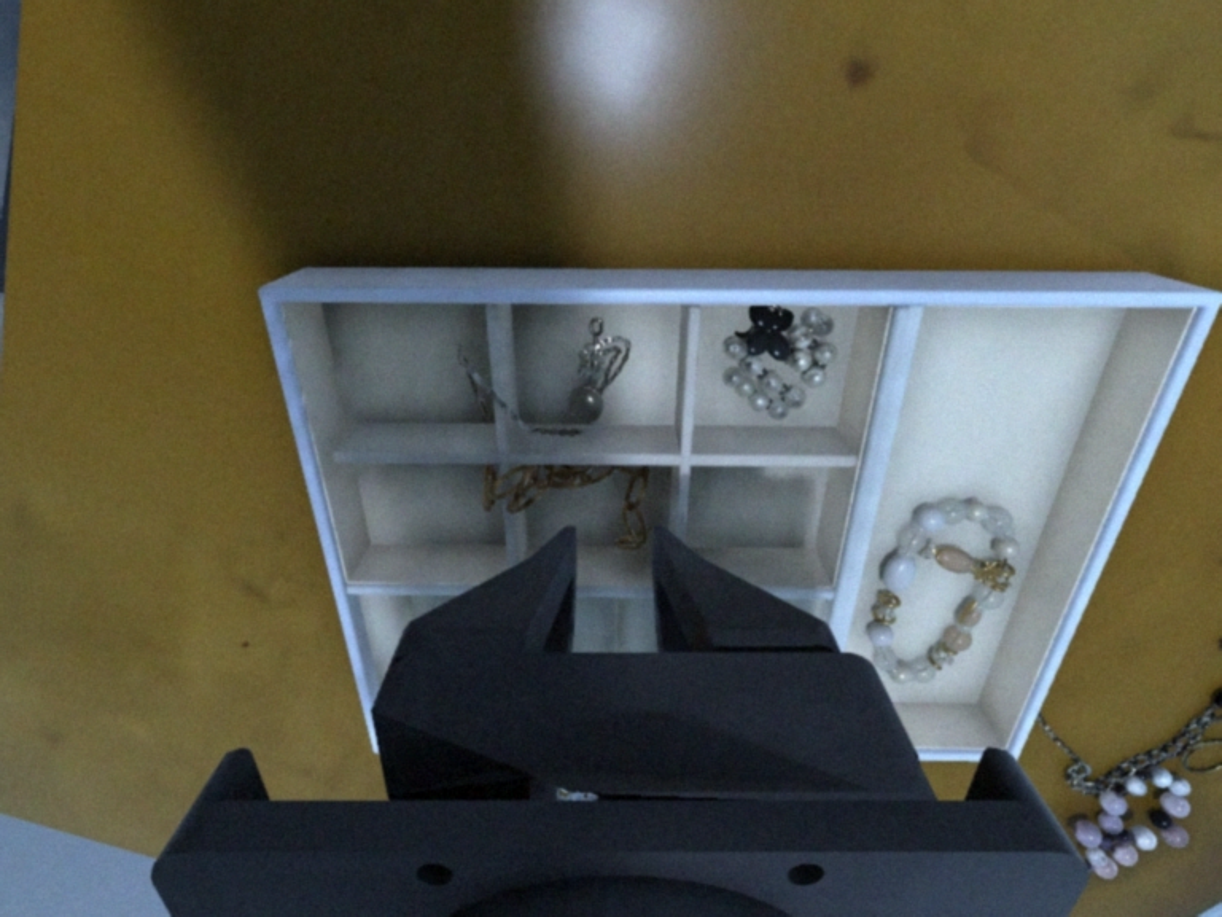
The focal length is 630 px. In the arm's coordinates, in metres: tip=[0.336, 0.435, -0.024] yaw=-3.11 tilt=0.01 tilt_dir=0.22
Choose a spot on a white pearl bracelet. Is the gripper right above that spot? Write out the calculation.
White pearl bracelet: at (810, 325)
Where the gripper would land: (615, 504)
Offset right in the image ≈ 0.050 m
Offset up in the image ≈ 0.056 m
Image right, in the arm's axes = (cos(yaw), sin(yaw)) = (cos(-3.11), sin(-3.11)) = (-1.000, -0.032)
Image up, in the arm's axes = (-sin(yaw), cos(yaw)) = (0.032, -1.000)
Move = offset right × image right + offset up × image up = 0.050 × (-1.000, -0.032) + 0.056 × (0.032, -1.000) = (-0.048, -0.058) m
Target = tip + move = (0.336, 0.435) + (-0.048, -0.058) = (0.288, 0.377) m
Length of the move = √((-0.048)² + (-0.058)²) = 0.075 m
Lined up (within 0.02 m)? 0.075 ≥ 0.02, so no
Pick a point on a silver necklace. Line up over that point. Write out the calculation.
Silver necklace: at (578, 406)
Where the gripper would land: (615, 504)
Offset right in the image ≈ -0.010 m
Offset up in the image ≈ 0.034 m
Image right, in the arm's axes = (cos(yaw), sin(yaw)) = (cos(-3.11), sin(-3.11)) = (-1.000, -0.032)
Image up, in the arm's axes = (-sin(yaw), cos(yaw)) = (0.032, -1.000)
Move = offset right × image right + offset up × image up = -0.010 × (-1.000, -0.032) + 0.034 × (0.032, -1.000) = (0.011, -0.034) m
Target = tip + move = (0.336, 0.435) + (0.011, -0.034) = (0.347, 0.401) m
Length of the move = √(0.011² + (-0.034)²) = 0.036 m
Lined up before moving (within 0.02 m)? 0.036 ≥ 0.02, so no
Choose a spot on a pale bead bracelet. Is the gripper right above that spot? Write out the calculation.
Pale bead bracelet: at (912, 540)
Where the gripper would land: (615, 504)
Offset right in the image ≈ 0.088 m
Offset up in the image ≈ -0.007 m
Image right, in the arm's axes = (cos(yaw), sin(yaw)) = (cos(-3.11), sin(-3.11)) = (-1.000, -0.032)
Image up, in the arm's axes = (-sin(yaw), cos(yaw)) = (0.032, -1.000)
Move = offset right × image right + offset up × image up = 0.088 × (-1.000, -0.032) + (-0.007) × (0.032, -1.000) = (-0.088, 0.004) m
Target = tip + move = (0.336, 0.435) + (-0.088, 0.004) = (0.248, 0.439) m
Length of the move = √((-0.088)² + 0.004²) = 0.088 m
Lined up (within 0.02 m)? 0.088 ≥ 0.02, so no
